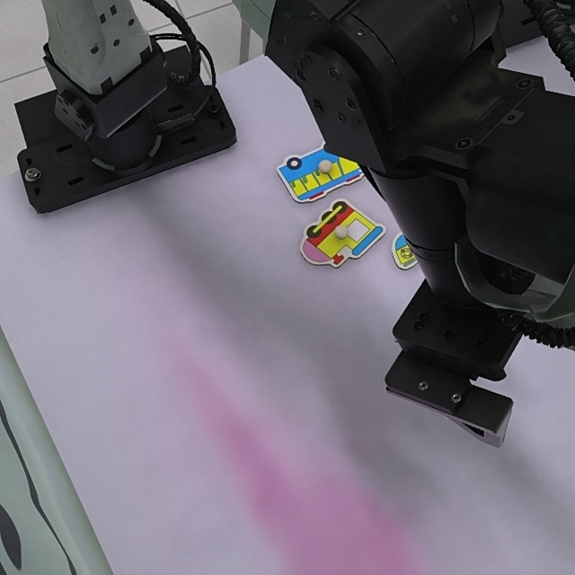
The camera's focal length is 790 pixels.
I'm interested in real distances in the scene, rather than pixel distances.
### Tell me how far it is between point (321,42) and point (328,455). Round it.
approx. 40 cm

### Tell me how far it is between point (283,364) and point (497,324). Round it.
approx. 29 cm

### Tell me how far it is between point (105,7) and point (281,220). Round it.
approx. 25 cm

